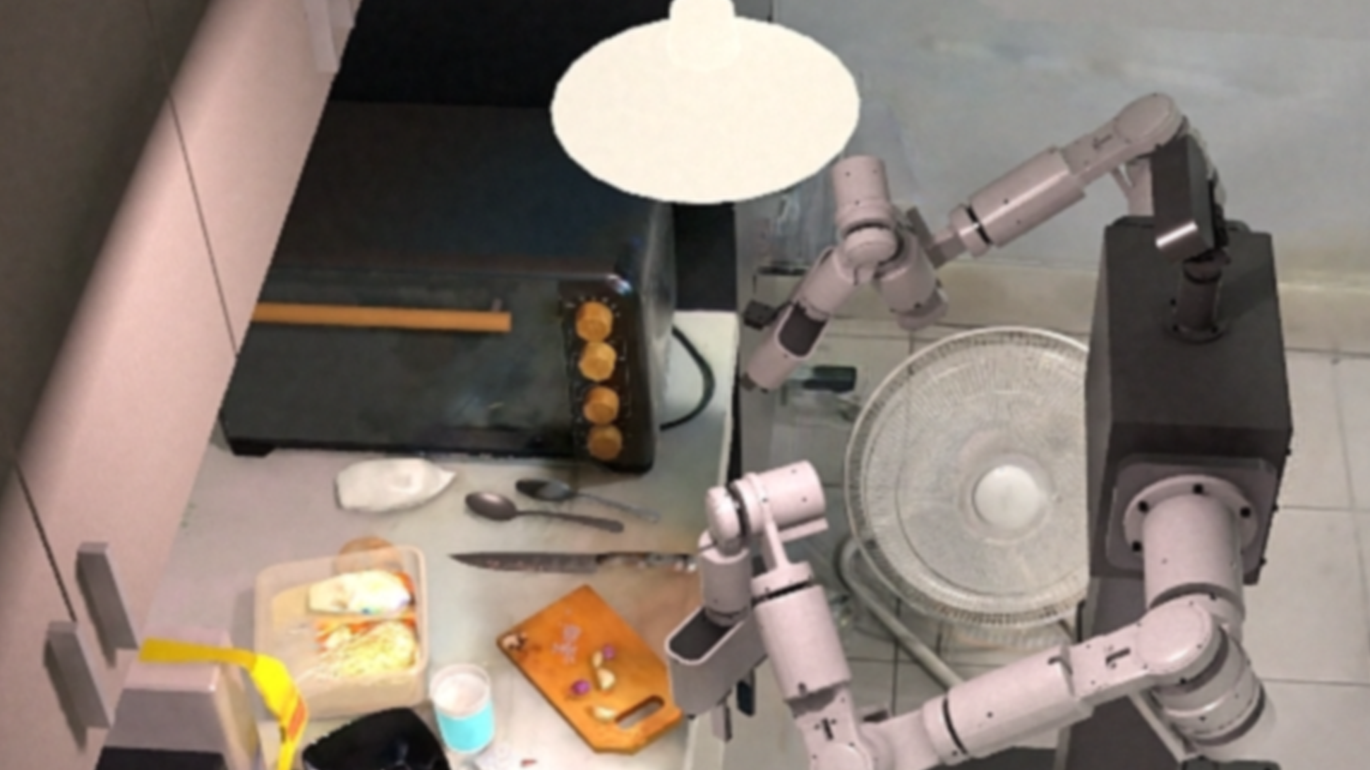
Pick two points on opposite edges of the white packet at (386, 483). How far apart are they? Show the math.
Actual span ≈ 14.3 cm
Edge pixels: (338, 489), (453, 477)
Apparent span = √((453 − 338)² + (489 − 477)²) = 116 px
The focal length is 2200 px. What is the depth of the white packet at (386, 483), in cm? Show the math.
Depth = focal length × actual span / apparent span = 2200 × 14.3 / 116 = 271.2 cm
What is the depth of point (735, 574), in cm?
214.1
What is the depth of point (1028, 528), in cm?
344.8
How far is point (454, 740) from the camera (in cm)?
246.1
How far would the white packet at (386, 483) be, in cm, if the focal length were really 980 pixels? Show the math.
Depth = focal length × actual span / apparent span = 980 × 14.3 / 116 = 120.8 cm
